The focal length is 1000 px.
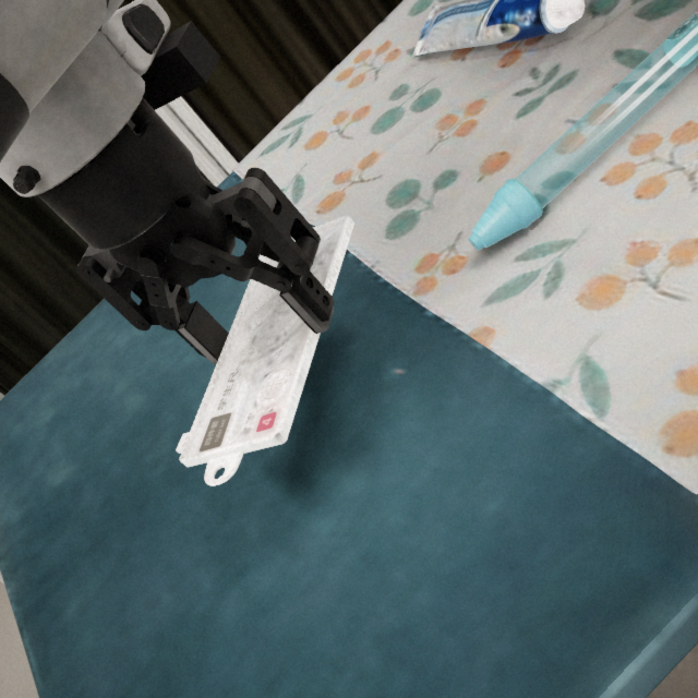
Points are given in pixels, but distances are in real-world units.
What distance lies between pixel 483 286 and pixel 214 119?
2.518ft

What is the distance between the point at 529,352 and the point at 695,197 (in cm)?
13.3

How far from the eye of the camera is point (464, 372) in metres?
0.604

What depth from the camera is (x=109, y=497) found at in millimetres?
752

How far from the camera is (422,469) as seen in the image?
57.0 cm

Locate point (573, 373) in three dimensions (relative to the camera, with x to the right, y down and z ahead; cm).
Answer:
(12.3, 1.3, 54.7)

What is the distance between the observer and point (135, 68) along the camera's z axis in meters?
0.503

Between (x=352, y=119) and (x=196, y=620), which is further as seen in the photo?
(x=352, y=119)

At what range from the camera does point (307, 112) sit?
1003 mm

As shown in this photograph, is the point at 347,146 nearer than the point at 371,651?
No

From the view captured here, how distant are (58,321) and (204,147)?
1.090ft

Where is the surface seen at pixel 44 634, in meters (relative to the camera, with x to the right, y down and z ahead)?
(-0.210, 0.197, 0.687)

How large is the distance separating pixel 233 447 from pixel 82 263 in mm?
142

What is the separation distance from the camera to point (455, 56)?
0.887m

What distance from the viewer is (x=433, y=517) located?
541 millimetres

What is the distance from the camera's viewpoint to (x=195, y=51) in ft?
1.764

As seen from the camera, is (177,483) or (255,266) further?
(177,483)
